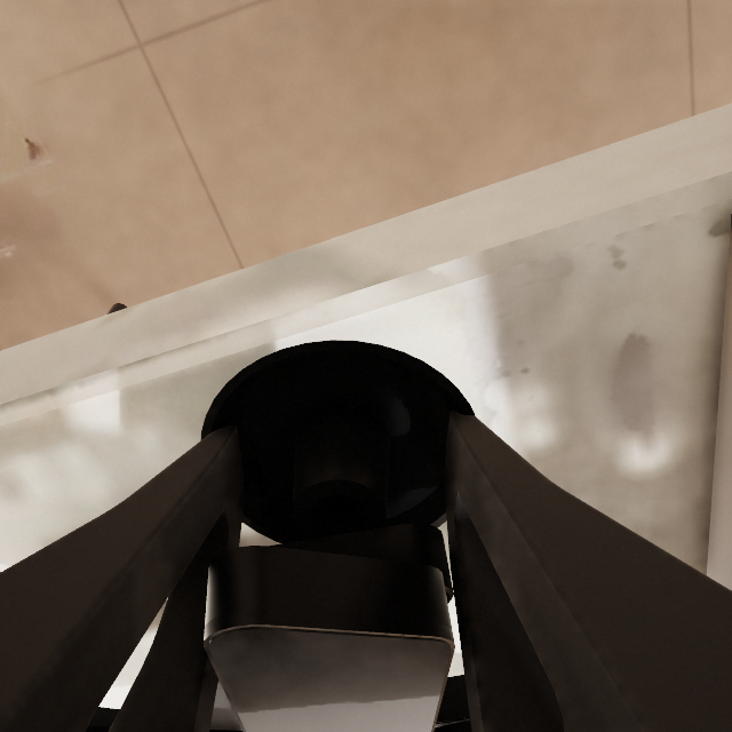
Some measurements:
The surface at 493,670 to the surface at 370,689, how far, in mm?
About 18 mm, straight-line.
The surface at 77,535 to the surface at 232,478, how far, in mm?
About 37 mm, straight-line.
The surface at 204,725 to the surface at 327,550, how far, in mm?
About 29 mm, straight-line.
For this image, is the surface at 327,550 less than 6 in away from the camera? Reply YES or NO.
YES
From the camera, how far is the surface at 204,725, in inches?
The camera is 3.6 in from the surface at 204,725.
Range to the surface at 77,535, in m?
Estimated at 0.069 m.
